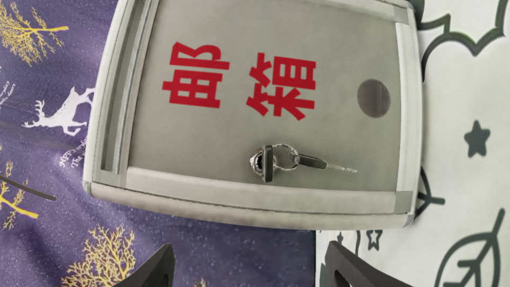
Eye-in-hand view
Input: Is the silver metal mailbox seen at (218, 29) to your left, gripper-wise? Reply YES or NO.
Output: YES
Input: How far left or right should I steer the arm to line up with the dark grey keys seen at (267, 159) (centimeters)?
Output: 1.0 centimeters right
Input: Want to know: the spot at pixel (237, 4) or the spot at pixel (104, 281), nearer the gripper tips?
Output: the spot at pixel (237, 4)
